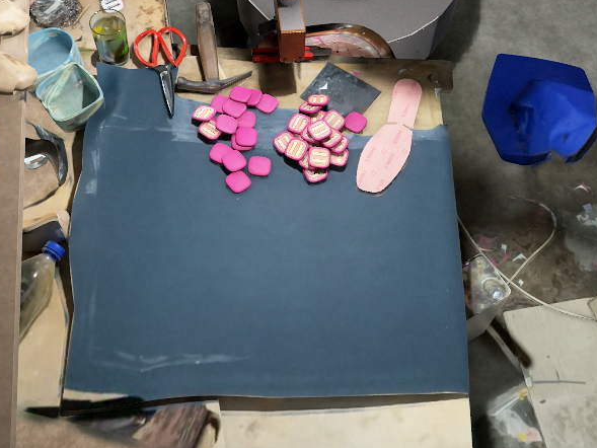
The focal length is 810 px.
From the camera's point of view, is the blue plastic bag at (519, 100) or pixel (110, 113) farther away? The blue plastic bag at (519, 100)
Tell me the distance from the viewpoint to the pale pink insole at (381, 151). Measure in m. Approximately 1.48 m
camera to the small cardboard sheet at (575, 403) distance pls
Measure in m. Approximately 1.79 m
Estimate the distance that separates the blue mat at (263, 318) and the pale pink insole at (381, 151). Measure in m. Approximately 0.38 m
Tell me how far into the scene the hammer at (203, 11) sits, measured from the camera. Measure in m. Approximately 1.57 m
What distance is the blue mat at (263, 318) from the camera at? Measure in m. Approximately 1.34 m
